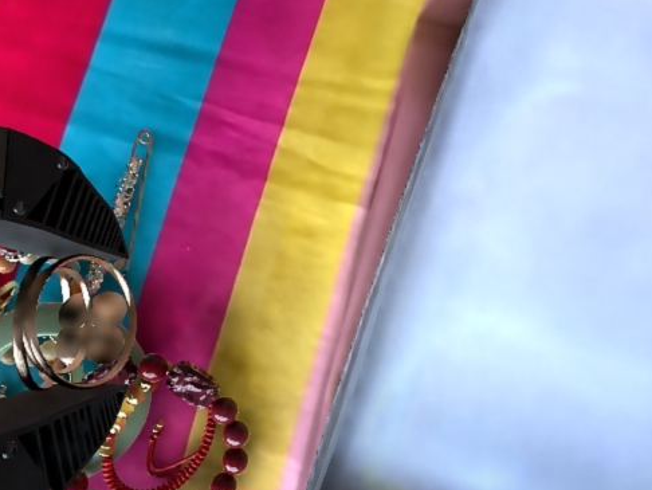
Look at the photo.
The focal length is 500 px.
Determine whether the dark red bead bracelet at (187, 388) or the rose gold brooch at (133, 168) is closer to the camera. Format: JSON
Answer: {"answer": "dark red bead bracelet"}
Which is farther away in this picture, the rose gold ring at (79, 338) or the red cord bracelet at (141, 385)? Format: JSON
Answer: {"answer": "red cord bracelet"}
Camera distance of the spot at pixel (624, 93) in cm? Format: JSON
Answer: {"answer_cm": 23.7}
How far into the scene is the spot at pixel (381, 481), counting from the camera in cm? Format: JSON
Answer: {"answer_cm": 22.4}
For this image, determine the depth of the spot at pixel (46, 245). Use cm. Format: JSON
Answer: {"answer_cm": 14.8}
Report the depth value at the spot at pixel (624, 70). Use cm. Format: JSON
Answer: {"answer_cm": 23.9}
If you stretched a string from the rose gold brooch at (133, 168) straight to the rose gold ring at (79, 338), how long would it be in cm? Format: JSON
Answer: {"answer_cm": 10.6}
